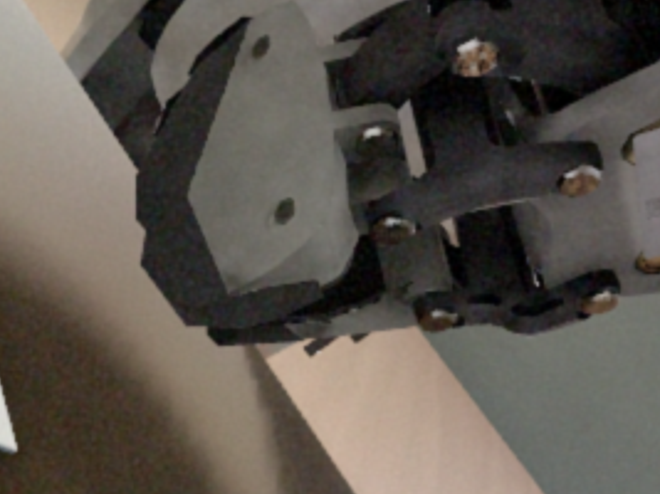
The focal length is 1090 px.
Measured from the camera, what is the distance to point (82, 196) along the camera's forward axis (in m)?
0.374

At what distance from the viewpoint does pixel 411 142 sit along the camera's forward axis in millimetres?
526

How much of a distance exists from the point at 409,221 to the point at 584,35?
0.042 m

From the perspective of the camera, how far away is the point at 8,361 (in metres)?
0.263

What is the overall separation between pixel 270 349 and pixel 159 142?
472 millimetres

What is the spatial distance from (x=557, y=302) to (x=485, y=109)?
0.052 meters

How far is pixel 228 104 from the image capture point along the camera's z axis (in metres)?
0.213

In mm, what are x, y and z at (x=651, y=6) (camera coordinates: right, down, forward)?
(56, -42, 192)

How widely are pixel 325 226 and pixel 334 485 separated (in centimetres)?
24.0

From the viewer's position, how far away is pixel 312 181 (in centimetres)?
18.8

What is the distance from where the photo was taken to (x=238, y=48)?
217mm

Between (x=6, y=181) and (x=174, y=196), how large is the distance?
13.3 cm

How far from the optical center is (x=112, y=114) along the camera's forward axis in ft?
2.713

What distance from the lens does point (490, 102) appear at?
197 millimetres

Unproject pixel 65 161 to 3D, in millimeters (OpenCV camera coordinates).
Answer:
(-93, -30, 381)

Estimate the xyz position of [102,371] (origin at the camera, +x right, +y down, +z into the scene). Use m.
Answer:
(-0.064, 0.035, 0.302)

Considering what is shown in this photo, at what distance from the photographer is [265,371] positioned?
1.377ft
